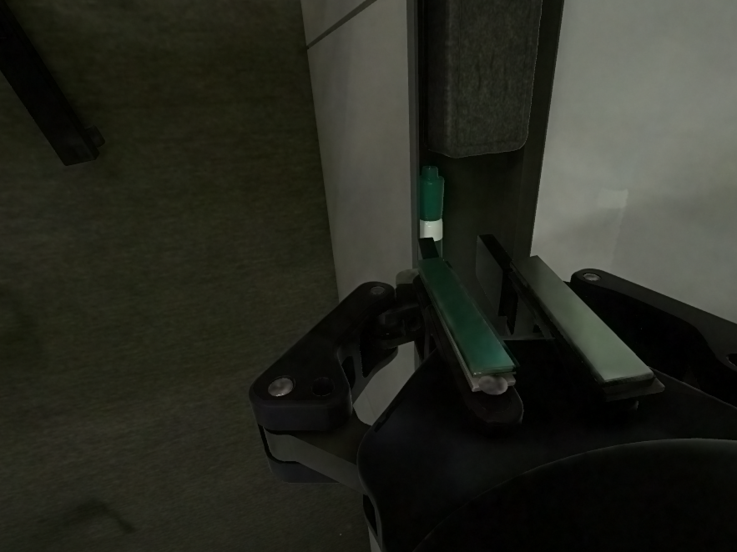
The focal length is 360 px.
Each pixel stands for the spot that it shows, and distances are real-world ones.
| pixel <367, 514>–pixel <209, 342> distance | 126 cm |
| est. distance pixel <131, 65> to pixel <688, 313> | 110 cm |
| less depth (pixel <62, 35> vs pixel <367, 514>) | pixel <367, 514> |
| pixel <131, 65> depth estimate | 85 cm |
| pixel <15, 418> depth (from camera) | 115 cm |
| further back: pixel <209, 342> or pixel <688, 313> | pixel <209, 342> |
